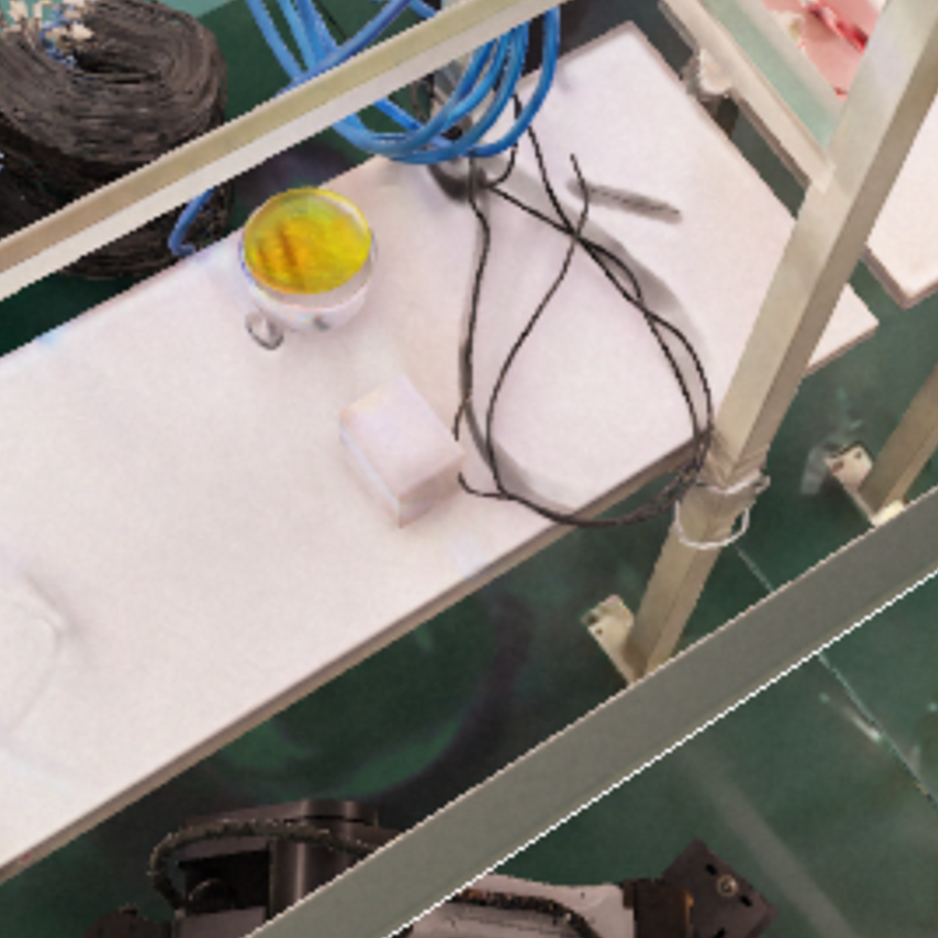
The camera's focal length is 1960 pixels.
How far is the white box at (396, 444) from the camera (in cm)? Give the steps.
Actual size ≈ 8.2 cm
Endpoints: (362, 399), (441, 503)
Size in the image = √((441 − 362)² + (503 − 399)²) = 131 px
Distance = focal length × actual size ÷ size in the image = 1960 × 8.2 ÷ 131 = 122.7 cm
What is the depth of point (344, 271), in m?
1.25
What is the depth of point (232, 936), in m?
1.14
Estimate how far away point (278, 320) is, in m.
1.26
